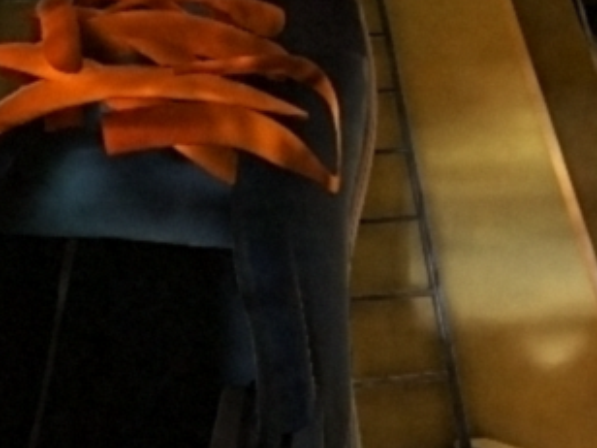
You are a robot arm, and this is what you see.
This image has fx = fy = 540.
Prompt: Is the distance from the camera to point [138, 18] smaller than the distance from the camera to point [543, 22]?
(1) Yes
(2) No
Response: 1

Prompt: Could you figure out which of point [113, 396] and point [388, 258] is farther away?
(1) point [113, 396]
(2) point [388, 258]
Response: 2

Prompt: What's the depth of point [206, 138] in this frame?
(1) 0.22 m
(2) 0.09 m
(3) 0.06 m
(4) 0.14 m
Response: 2

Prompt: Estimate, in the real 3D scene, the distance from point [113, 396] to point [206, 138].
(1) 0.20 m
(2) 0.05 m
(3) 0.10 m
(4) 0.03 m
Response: 3

